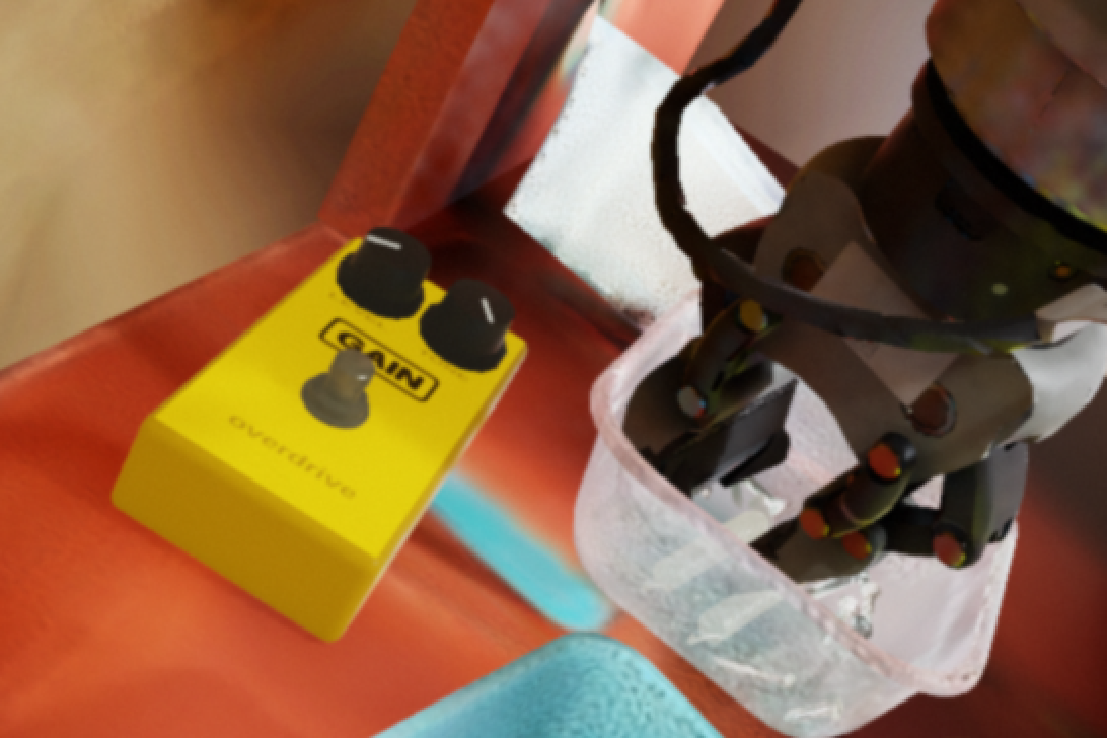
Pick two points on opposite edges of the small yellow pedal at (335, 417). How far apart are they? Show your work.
Actual size ≈ 5.9 cm
Opposite edges: (229, 346), (441, 488)
Apparent size = sqrt((441 - 229)^2 + (488 - 346)^2) = 255 px
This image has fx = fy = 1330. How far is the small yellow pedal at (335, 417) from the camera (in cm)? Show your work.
Depth = focal length * actual size / apparent size = 1330 * 5.9 / 255 = 30.8 cm
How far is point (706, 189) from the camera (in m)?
0.466
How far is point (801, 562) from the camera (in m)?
0.328
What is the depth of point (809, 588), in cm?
37.5
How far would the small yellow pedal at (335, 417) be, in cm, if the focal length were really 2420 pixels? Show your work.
Depth = focal length * actual size / apparent size = 2420 * 5.9 / 255 = 56.0 cm
